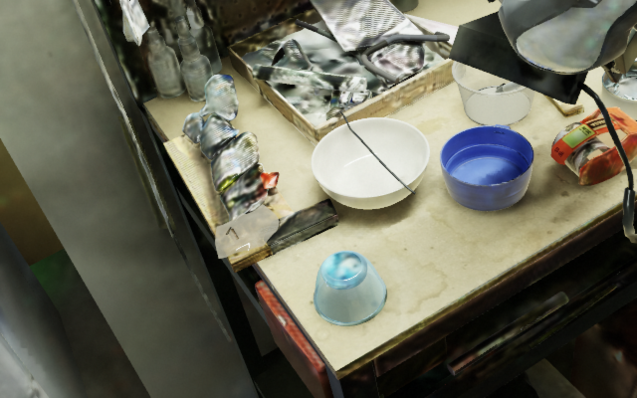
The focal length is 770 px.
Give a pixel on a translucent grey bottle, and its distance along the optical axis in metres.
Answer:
[167,69], 1.137 metres

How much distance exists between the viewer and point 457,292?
0.821 metres

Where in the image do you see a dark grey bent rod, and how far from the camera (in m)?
[363,59], 1.066 m

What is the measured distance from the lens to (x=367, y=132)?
984mm

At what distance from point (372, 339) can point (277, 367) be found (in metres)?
0.920

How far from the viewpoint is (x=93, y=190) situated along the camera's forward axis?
1281 mm

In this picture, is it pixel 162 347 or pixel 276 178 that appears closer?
pixel 276 178

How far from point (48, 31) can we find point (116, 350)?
46.78 inches

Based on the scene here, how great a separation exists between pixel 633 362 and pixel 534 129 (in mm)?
504

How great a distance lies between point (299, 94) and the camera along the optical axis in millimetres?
1092

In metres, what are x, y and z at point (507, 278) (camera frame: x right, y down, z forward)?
(0.206, 0.086, 0.841)

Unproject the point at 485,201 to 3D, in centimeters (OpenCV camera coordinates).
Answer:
(19.0, 0.3, 87.9)

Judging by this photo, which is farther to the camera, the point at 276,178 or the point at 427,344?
the point at 276,178

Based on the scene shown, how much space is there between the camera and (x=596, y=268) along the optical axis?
1024mm

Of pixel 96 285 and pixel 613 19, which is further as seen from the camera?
pixel 96 285

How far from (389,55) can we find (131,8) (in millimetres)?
372

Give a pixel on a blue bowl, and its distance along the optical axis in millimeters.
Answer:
[493, 165], 947 millimeters

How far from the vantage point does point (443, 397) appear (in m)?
0.918

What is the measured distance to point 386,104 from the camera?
3.408ft

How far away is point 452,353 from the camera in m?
0.966
